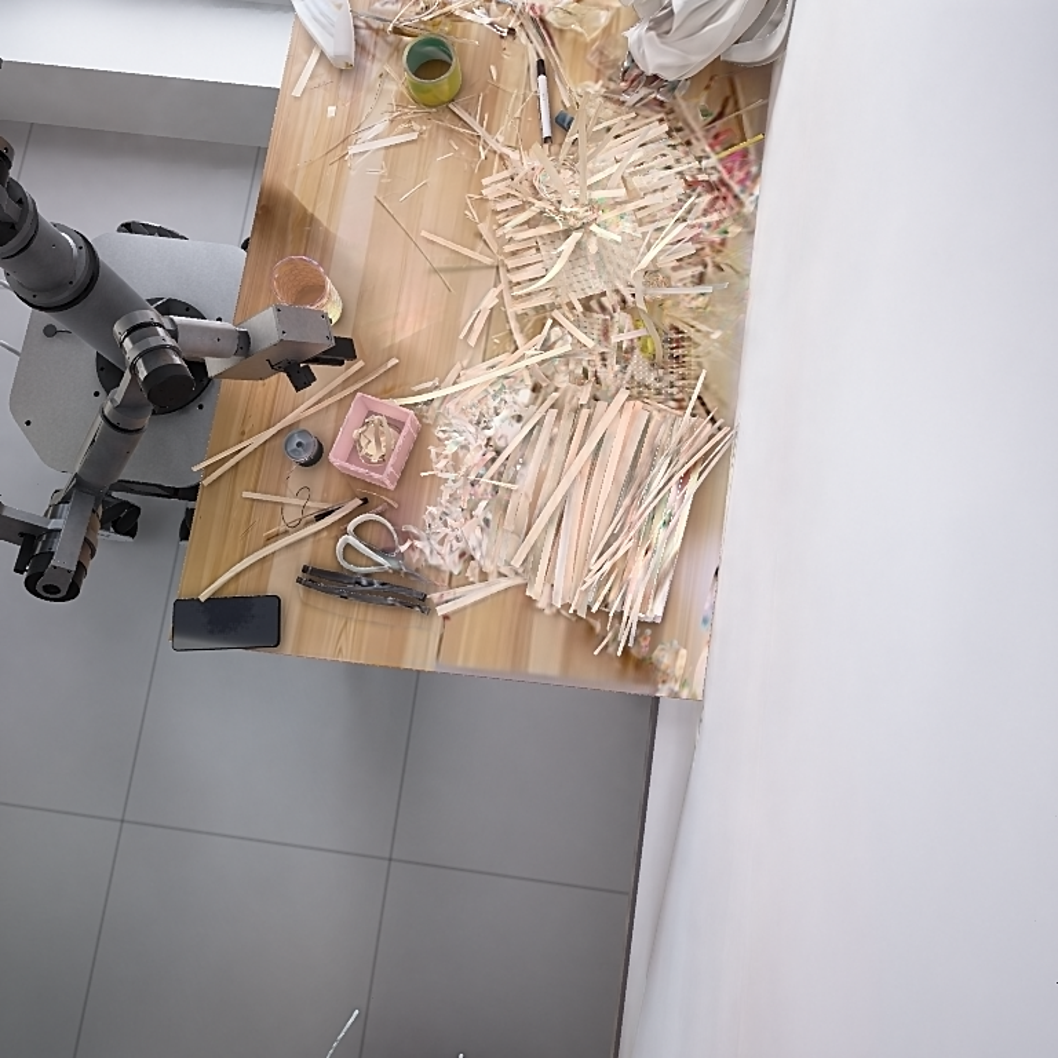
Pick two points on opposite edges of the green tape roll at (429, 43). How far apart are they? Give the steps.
Real size ≈ 8.5 cm
Edges: (405, 75), (458, 62)
Size in the image = √((458 - 405)² + (75 - 62)²) = 55 px
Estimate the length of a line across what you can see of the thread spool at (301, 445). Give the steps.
Real size ≈ 5.8 cm
Edges: (294, 430), (311, 465)
Size in the image = √((311 - 294)² + (465 - 430)²) = 39 px
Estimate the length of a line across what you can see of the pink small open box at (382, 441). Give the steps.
Real size ≈ 10.6 cm
Edges: (343, 425), (408, 453)
Size in the image = √((408 - 343)² + (453 - 425)²) = 71 px
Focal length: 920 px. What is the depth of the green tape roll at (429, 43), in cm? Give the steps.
Depth = focal length · real size / size in the image = 920 · 8.5 / 55 = 142.2 cm
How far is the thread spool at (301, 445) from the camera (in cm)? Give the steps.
Depth = focal length · real size / size in the image = 920 · 5.8 / 39 = 136.8 cm
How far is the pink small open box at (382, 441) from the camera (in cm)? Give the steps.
Depth = focal length · real size / size in the image = 920 · 10.6 / 71 = 137.4 cm
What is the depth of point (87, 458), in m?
1.049
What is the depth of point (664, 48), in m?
1.388
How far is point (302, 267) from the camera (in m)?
1.352
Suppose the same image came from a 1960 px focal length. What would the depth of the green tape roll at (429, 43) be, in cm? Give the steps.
Depth = focal length · real size / size in the image = 1960 · 8.5 / 55 = 302.9 cm
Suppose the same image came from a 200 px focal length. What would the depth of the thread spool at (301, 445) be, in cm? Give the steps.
Depth = focal length · real size / size in the image = 200 · 5.8 / 39 = 29.7 cm
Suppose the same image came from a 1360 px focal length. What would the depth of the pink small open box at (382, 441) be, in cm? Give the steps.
Depth = focal length · real size / size in the image = 1360 · 10.6 / 71 = 203.0 cm
